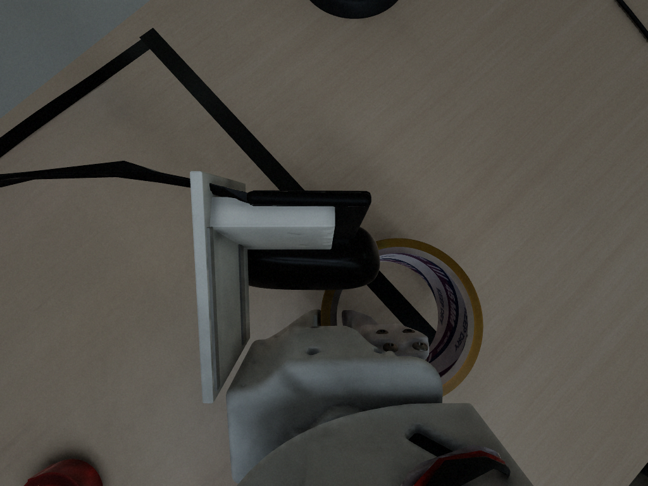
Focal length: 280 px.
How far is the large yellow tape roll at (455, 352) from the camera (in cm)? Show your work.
Real size: about 8.1 cm
Opposite edges: (411, 239), (471, 370)
Size in pixels = sqrt((471 - 411)^2 + (370 - 239)^2) = 144 px
Depth = focal length * real size / size in pixels = 280 * 8.1 / 144 = 15.8 cm
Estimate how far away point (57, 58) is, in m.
0.29
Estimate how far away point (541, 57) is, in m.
0.29
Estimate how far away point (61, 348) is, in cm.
24.4
